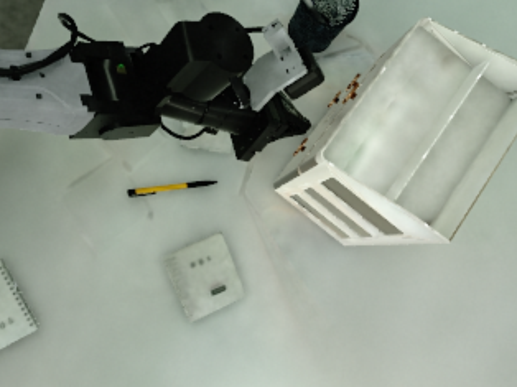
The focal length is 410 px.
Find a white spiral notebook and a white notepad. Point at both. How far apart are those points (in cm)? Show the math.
White spiral notebook: pixel (4, 310), depth: about 57.1 cm
White notepad: pixel (216, 287), depth: about 61.3 cm
Offset in the image plane: about 29.4 cm
Depth offset = 61.3 - 57.1 = 4.2 cm
Total distance = sqrt(offset in the image plane^2 + depth offset^2) = sqrt(29.4^2 + 4.2^2) = 29.7 cm
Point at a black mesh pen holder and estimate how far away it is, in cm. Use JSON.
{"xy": [303, 32], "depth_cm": 64.9}
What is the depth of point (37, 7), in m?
0.928
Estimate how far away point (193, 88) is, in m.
0.372
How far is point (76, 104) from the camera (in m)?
0.329
